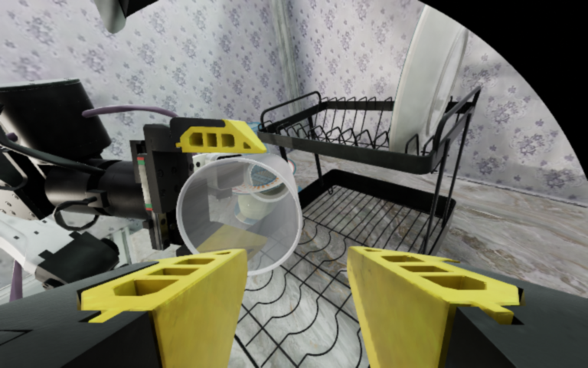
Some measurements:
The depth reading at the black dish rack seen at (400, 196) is 473 mm.
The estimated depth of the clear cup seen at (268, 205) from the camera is 265 mm.
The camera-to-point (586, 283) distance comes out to 306 mm.
